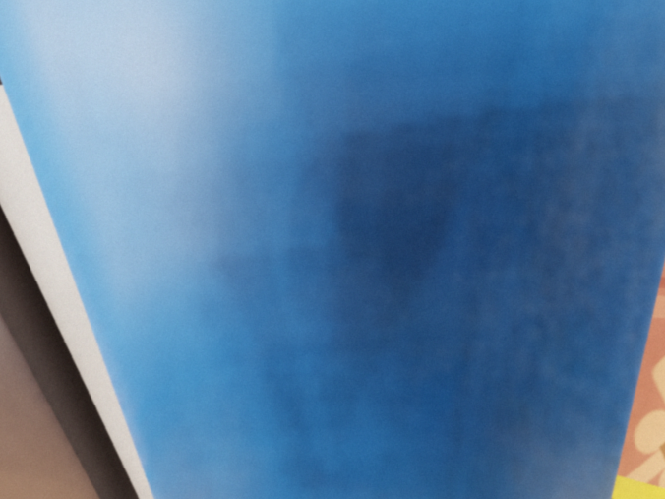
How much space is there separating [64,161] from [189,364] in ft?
0.050

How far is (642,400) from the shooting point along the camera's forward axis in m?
0.113

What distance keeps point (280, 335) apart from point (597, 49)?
25 millimetres

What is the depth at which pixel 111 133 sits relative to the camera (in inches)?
0.99

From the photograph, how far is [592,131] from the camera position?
23mm

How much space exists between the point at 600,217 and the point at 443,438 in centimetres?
1.9

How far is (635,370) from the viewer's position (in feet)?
0.093

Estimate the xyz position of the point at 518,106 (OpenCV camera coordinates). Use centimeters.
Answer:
(1.0, -0.8, 2.3)

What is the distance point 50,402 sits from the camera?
3.68 inches

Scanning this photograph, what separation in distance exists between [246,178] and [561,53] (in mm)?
18

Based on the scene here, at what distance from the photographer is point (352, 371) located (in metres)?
0.029

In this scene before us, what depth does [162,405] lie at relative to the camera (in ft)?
0.104

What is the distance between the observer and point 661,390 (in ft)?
0.363

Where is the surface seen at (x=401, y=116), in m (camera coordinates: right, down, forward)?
(0.004, -0.007, 0.024)

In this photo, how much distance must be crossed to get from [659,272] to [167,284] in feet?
0.104

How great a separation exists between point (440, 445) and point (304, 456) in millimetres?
11

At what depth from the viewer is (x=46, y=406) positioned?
0.093 metres

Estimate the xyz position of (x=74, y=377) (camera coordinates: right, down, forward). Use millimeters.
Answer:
(-62, 31, 102)
